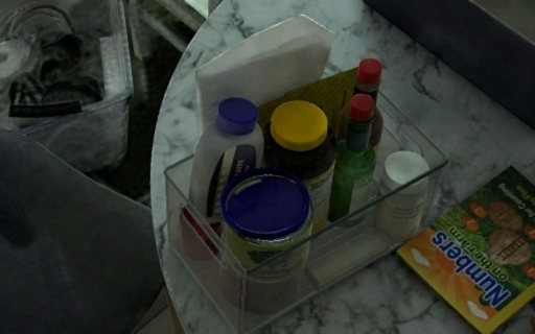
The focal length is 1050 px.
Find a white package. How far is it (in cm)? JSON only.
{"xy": [298, 60], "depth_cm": 103.5}
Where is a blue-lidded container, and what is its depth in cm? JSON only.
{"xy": [277, 218], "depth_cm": 98.8}
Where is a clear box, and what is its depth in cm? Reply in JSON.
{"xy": [256, 293], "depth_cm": 100.0}
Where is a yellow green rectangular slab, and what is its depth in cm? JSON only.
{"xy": [480, 241], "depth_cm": 113.5}
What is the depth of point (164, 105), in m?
1.254
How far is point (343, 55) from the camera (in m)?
1.322
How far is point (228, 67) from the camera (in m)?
0.991
